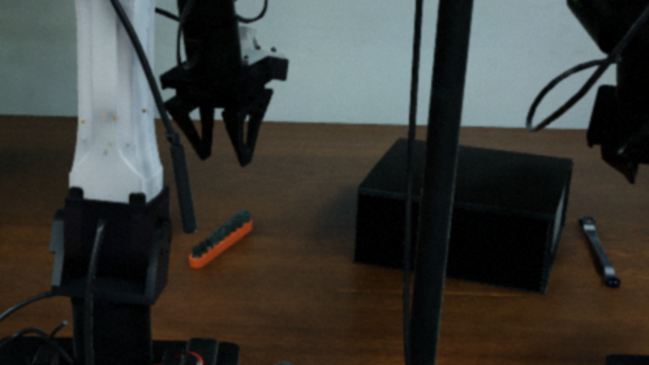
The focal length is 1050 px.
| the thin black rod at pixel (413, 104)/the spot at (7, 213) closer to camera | the thin black rod at pixel (413, 104) |
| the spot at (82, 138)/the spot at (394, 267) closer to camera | the spot at (82, 138) |
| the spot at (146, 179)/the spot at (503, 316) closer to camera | the spot at (146, 179) |
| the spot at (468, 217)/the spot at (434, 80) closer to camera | the spot at (434, 80) |
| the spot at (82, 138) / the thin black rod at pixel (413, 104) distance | 25 cm |
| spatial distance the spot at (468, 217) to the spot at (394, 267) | 10 cm |
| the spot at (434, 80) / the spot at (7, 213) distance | 67 cm |
